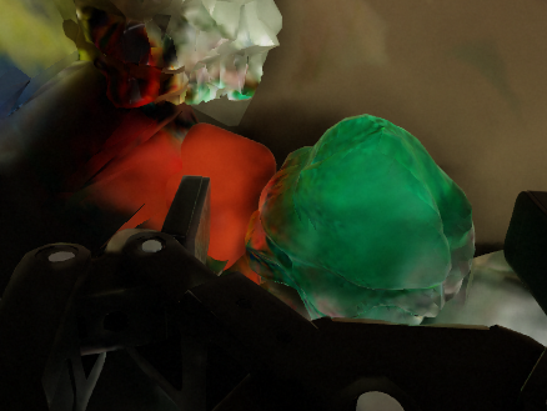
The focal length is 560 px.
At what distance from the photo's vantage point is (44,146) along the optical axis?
151 mm

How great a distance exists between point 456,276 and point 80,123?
0.403ft

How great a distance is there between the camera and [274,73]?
0.609 feet

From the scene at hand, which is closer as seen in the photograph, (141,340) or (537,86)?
(141,340)

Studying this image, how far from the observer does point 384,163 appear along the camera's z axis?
0.145 m

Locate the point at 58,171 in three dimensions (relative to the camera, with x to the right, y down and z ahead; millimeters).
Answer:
(-60, -9, 152)

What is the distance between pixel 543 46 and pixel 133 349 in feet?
0.424

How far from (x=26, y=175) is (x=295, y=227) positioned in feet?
0.251

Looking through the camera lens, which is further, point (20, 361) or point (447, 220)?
point (447, 220)

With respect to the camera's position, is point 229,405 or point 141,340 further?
point 141,340

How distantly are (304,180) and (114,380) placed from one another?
0.264 feet

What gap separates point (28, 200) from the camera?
149mm

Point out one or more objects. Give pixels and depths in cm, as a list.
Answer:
- green toy (411, 227): 15.1 cm

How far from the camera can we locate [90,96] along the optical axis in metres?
0.162

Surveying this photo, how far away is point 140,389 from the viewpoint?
165 mm

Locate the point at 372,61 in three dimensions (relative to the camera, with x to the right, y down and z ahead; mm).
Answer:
(30, -44, 171)

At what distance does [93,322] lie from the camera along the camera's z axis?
10.8cm

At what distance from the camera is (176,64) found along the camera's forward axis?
0.158 meters
